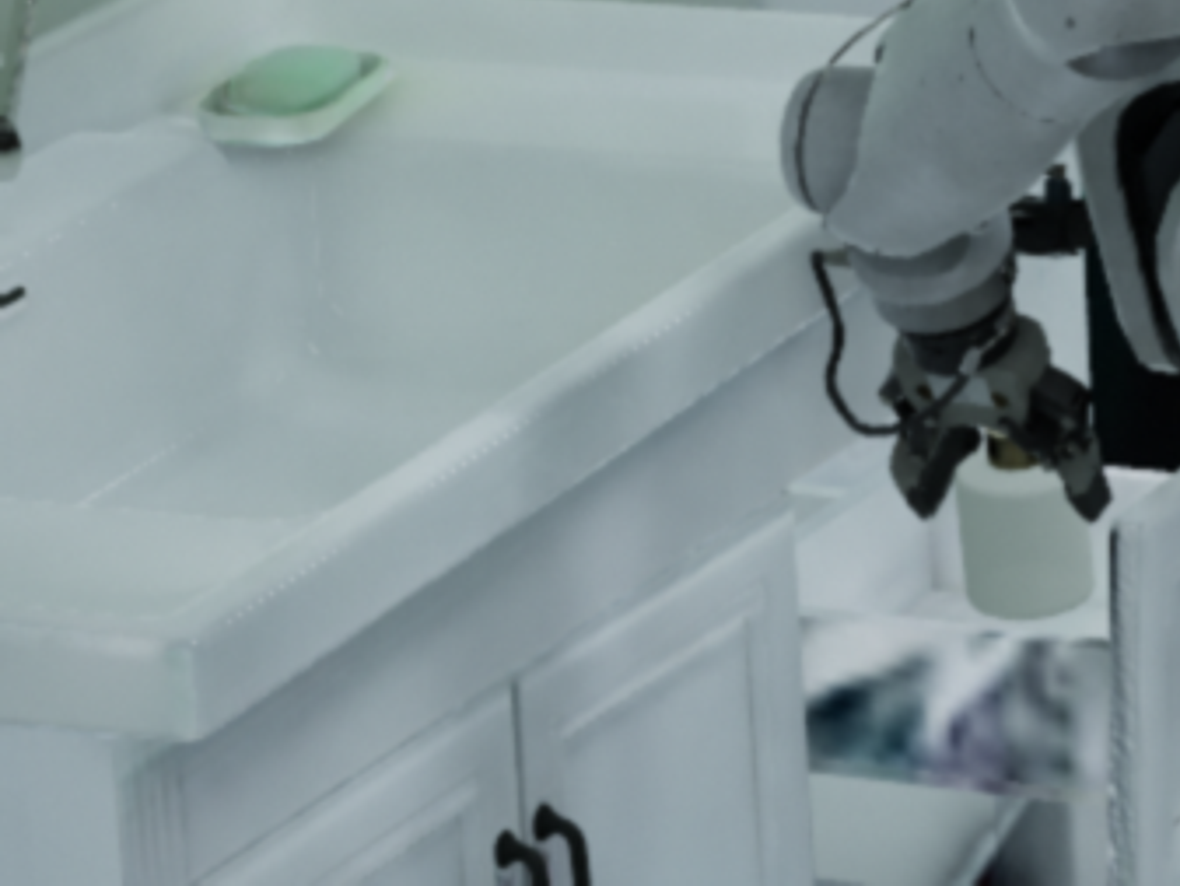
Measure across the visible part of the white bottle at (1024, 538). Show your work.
Physical size ≈ 7.8 cm
Edge pixels: (1018, 469), (1033, 619)
Size in pixels = √((1033 - 1018)² + (619 - 469)²) = 151 px
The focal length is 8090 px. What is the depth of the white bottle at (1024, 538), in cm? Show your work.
Distance from the camera = focal length × physical size / size in pixels = 8090 × 7.8 / 151 = 417.9 cm
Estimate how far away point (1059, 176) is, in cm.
409.1
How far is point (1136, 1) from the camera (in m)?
3.63
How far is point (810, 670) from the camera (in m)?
4.12
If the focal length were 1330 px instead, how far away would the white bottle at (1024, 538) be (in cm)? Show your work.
Distance from the camera = focal length × physical size / size in pixels = 1330 × 7.8 / 151 = 68.7 cm
